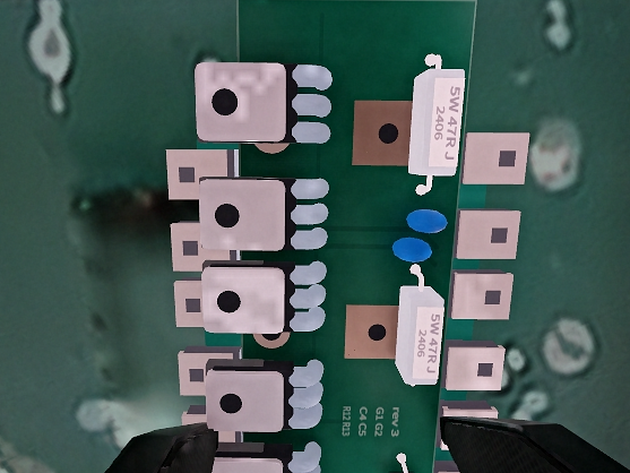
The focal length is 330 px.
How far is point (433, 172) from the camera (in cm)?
6.3
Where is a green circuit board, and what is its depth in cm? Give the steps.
Position in the image: (310, 380)
Endpoints: (200, 238), (454, 240)
Span in pixels = sqrt((454 - 200)^2 + (240 - 238)^2) = 254 px
Real span ≈ 5.5 cm
Depth = focal length * real span / span in pixels = 330 * 5.5 / 254 = 7.1 cm
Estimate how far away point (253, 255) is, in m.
0.074
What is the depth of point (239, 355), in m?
0.106
